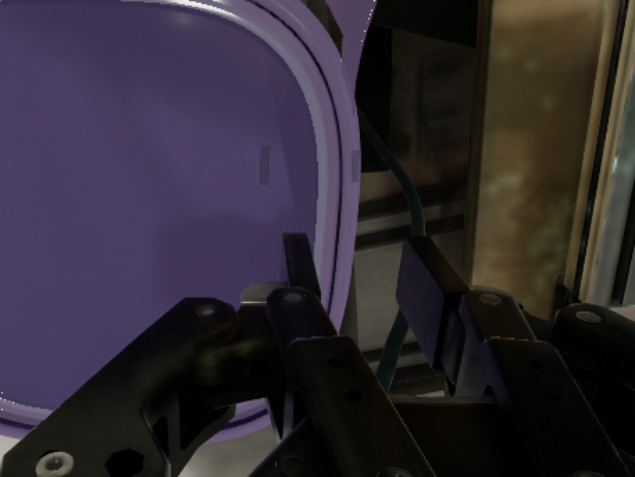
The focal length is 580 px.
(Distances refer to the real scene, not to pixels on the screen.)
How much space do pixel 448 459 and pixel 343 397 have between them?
0.058ft

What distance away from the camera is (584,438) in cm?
8.5

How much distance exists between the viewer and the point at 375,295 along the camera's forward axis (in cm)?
125.6

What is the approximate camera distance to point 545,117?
1.322ft

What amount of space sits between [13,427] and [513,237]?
1.143 feet

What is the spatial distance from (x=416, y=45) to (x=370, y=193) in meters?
0.281

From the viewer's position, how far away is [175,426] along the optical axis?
0.104m

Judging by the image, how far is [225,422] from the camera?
0.123 m

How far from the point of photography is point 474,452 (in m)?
0.090

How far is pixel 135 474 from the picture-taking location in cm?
7.6

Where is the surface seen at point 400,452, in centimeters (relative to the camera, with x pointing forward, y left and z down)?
(7.9, -1.1, 2.9)

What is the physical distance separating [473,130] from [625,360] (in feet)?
1.048

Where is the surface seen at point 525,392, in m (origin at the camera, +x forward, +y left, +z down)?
(0.094, -0.032, 0.024)

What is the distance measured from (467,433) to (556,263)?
1.257ft

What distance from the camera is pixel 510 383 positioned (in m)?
0.097

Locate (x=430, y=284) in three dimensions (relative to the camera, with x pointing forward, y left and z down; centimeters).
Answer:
(14.9, -2.7, 1.2)

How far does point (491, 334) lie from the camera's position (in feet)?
0.386

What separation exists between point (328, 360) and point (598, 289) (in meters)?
0.367
